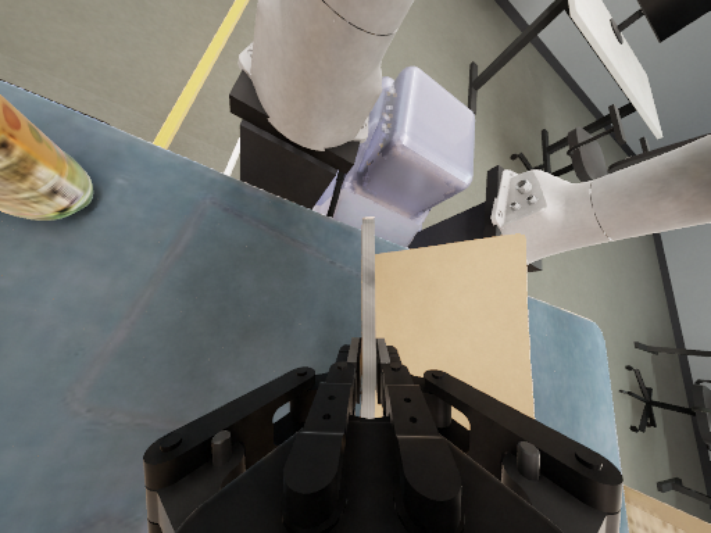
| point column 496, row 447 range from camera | 0.073 m |
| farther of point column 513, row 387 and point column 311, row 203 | point column 311, row 203 |
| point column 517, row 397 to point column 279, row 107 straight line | 0.370 m |
